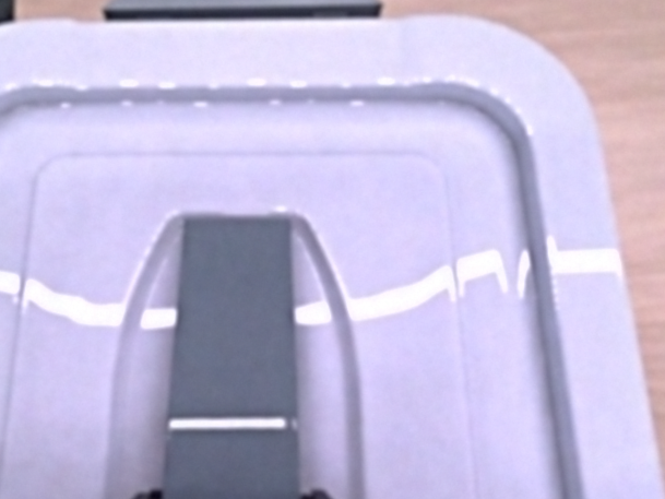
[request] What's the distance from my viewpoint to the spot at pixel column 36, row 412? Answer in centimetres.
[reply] I'd say 9.7 centimetres.
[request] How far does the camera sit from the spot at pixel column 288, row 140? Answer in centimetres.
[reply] Somewhere near 13.5 centimetres.
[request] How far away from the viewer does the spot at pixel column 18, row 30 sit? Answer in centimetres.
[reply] The depth is 13.2 centimetres.
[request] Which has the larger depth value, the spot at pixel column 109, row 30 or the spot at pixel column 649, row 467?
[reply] Looks like the spot at pixel column 109, row 30.
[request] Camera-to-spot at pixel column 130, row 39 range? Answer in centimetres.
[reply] Depth: 13.7 centimetres.
